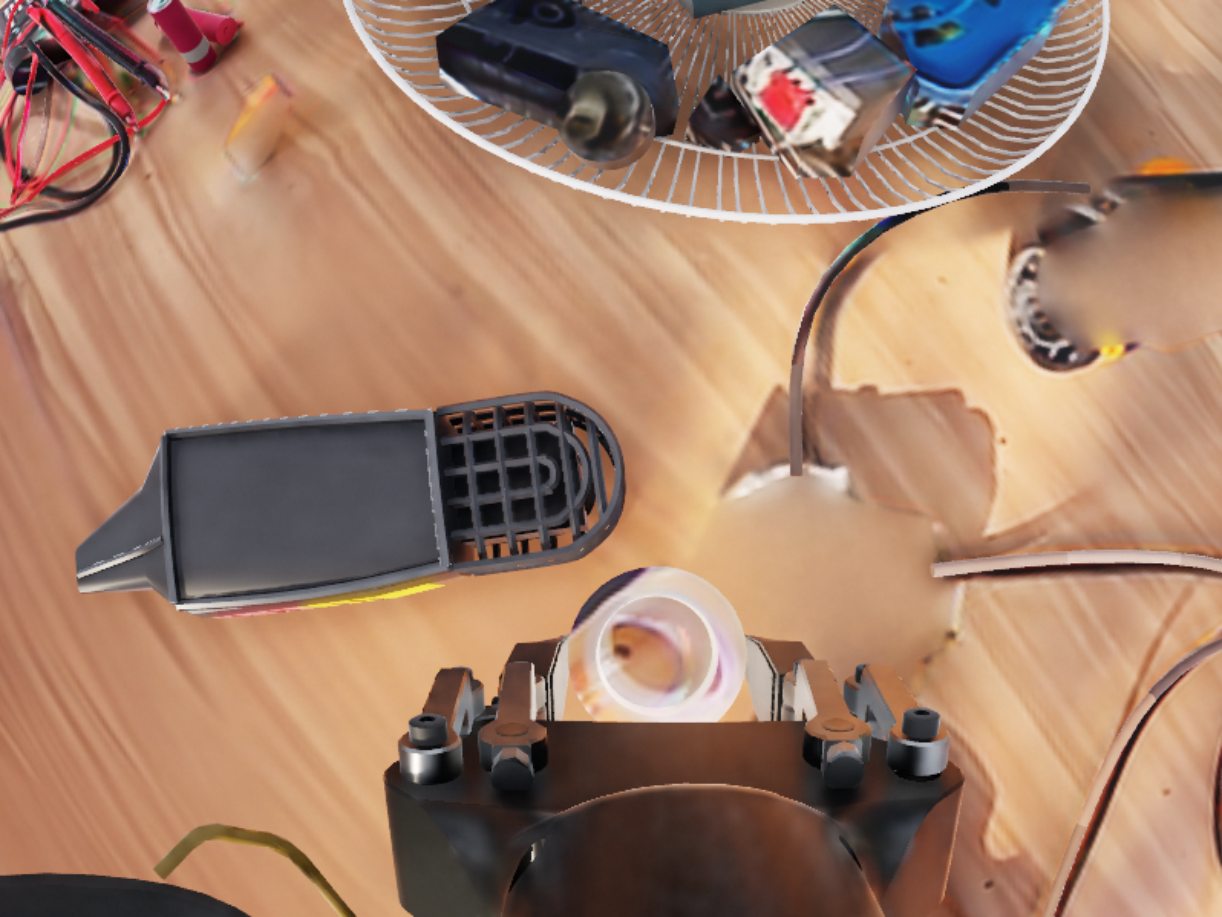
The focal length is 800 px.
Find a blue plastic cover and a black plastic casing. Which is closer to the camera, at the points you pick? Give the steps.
Blue plastic cover: pixel (988, 3), depth ≈ 26.9 cm
Black plastic casing: pixel (222, 515), depth ≈ 23.5 cm
Comparison: 23.5 < 26.9
Answer: black plastic casing
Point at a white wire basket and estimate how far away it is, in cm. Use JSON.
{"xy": [467, 133], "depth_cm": 24.7}
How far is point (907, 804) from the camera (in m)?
0.109
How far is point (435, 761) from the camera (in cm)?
11.1
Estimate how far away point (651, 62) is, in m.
0.271
